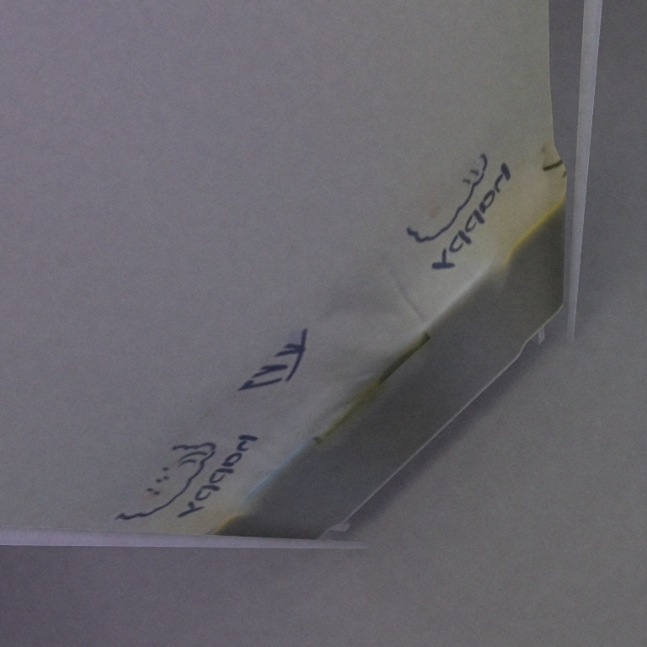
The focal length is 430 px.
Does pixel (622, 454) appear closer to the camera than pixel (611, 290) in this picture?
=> Yep.
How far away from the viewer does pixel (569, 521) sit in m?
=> 1.21
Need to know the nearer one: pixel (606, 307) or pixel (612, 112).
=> pixel (606, 307)
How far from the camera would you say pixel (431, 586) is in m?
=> 1.29
